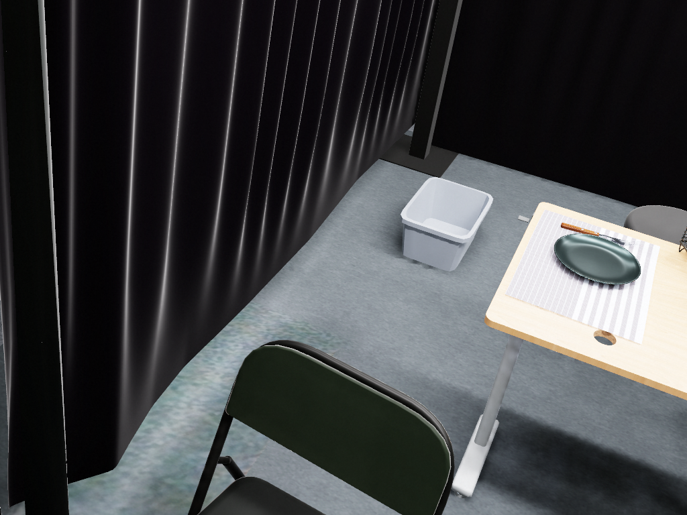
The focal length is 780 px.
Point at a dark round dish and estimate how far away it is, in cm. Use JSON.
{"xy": [579, 248], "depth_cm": 195.1}
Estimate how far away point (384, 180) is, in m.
3.476
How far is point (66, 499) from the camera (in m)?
1.440
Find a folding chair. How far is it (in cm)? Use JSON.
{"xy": [367, 420], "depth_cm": 132.1}
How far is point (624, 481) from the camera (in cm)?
221.1
